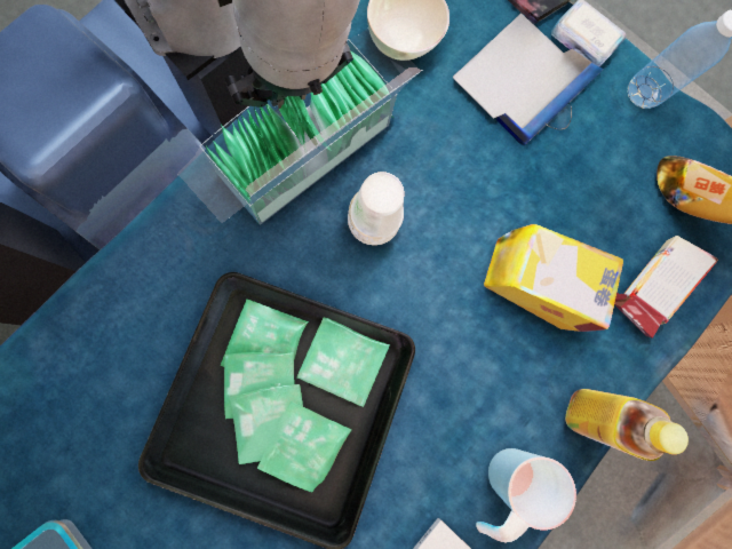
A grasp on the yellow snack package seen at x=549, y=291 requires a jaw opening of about 114mm.
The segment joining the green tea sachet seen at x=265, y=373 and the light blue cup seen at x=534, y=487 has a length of 378mm.
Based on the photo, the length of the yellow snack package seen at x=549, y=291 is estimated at 165mm.
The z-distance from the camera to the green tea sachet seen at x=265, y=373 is 670mm.
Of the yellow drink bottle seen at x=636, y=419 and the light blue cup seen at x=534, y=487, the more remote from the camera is the light blue cup.
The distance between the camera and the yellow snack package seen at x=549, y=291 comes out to 661mm.
